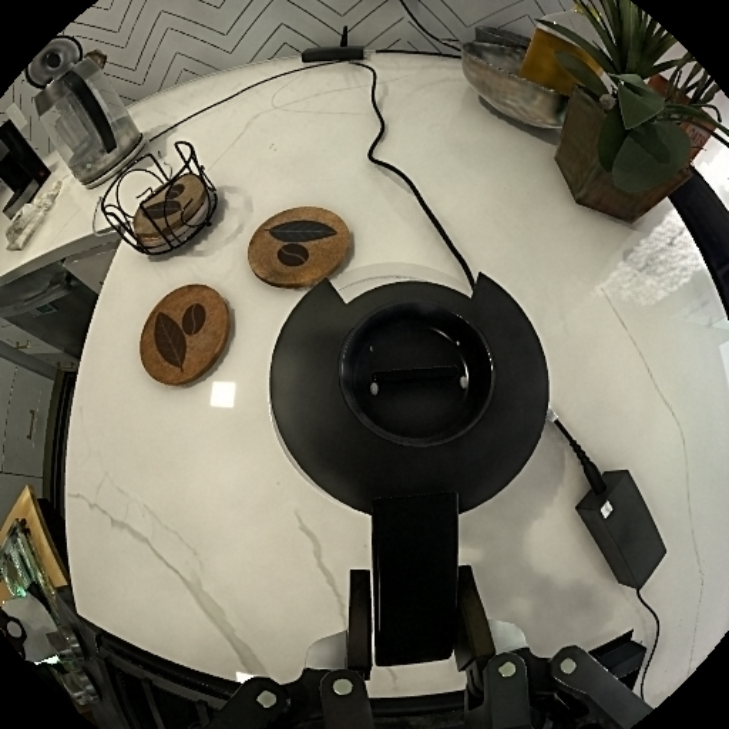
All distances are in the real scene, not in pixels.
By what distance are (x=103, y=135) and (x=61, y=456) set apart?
1.697m

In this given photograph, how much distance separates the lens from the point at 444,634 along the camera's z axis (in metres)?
0.069

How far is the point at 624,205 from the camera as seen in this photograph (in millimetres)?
272

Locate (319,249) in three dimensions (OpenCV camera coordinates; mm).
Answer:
(-40, -103, 265)

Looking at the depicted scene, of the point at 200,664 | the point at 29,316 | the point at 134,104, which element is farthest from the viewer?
the point at 29,316

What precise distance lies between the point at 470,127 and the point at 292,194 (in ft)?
0.986

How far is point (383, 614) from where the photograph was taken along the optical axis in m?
0.071

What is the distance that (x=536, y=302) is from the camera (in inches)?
10.06

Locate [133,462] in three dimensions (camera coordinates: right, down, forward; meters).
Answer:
(-0.206, 0.087, 0.214)

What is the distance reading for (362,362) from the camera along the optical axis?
0.111 meters

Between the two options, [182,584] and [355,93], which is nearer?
[182,584]

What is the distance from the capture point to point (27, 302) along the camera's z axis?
0.399 metres

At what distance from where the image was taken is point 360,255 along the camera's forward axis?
27.3 centimetres

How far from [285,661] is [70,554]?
0.253m

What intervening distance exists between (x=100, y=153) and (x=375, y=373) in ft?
2.048

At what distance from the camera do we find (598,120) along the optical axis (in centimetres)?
20.1
